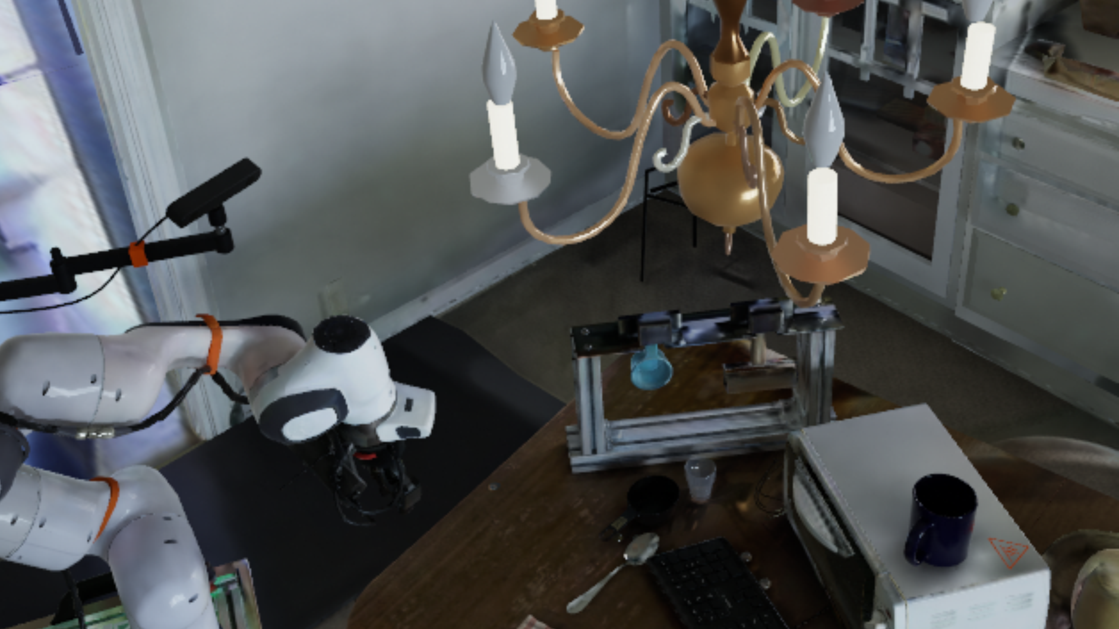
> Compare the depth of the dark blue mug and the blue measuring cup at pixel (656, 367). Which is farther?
blue measuring cup
